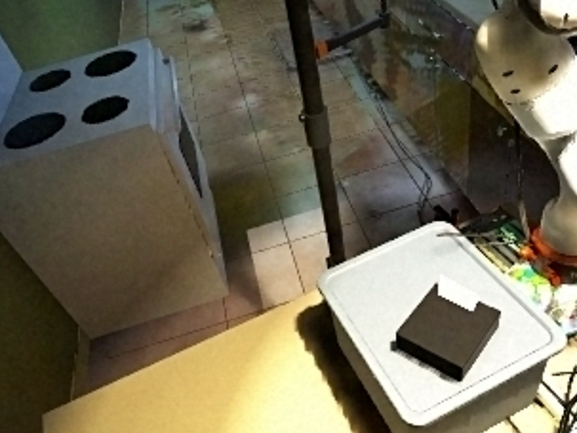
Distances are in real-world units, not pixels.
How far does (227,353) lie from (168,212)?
93.0 cm

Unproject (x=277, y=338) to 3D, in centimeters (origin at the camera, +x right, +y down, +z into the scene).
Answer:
(-2.5, 26.9, 111.7)

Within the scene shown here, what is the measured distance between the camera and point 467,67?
1892mm

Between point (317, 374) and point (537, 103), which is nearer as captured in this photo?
point (537, 103)

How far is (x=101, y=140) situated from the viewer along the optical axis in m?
1.689

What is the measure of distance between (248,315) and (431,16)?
1.470 meters

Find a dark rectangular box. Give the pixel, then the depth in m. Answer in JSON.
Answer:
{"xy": [450, 315], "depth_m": 0.794}

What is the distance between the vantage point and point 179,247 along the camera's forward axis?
2.046m

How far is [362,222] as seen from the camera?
2468mm

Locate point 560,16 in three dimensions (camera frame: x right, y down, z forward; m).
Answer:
(0.298, -0.219, 0.545)

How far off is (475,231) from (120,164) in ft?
3.875

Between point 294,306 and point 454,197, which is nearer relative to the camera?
point 294,306

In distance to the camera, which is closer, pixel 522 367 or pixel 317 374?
pixel 522 367

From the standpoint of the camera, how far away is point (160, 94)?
1933mm

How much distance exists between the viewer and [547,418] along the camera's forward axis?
88.3 cm

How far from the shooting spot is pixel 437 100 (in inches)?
89.99

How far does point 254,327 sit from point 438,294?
47.6 centimetres

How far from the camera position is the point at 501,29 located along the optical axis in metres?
0.642
